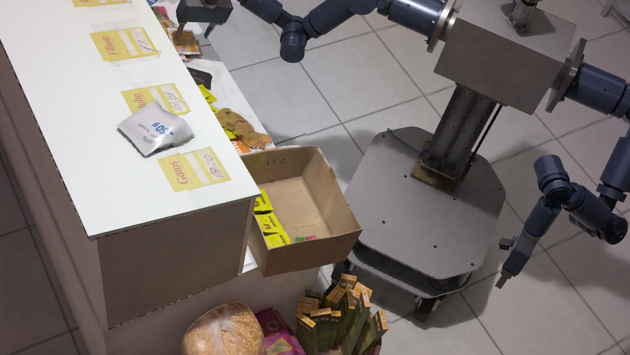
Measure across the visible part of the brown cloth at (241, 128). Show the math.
Physical span ≈ 18.7 cm
Endpoints: (217, 112), (266, 146)
Span in the image = √((266 − 217)² + (146 − 112)²) = 60 px
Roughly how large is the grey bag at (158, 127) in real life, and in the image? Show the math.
Physical span ≈ 12.3 cm
Endpoints: (135, 144), (176, 115)
Span in the image = √((176 − 135)² + (144 − 115)²) = 50 px
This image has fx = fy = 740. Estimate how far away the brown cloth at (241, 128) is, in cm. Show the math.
Distance from the camera = focal length × physical span ÷ span in the image = 740 × 18.7 ÷ 60 = 230.6 cm
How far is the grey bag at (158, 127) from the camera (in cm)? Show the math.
Distance from the camera = focal length × physical span ÷ span in the image = 740 × 12.3 ÷ 50 = 182.0 cm
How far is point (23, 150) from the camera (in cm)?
219.9
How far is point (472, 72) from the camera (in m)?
1.980
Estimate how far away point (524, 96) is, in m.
1.966
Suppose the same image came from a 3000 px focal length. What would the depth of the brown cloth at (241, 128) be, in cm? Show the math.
Distance from the camera = focal length × physical span ÷ span in the image = 3000 × 18.7 ÷ 60 = 935.0 cm
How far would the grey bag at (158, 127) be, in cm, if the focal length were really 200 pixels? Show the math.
Distance from the camera = focal length × physical span ÷ span in the image = 200 × 12.3 ÷ 50 = 49.2 cm
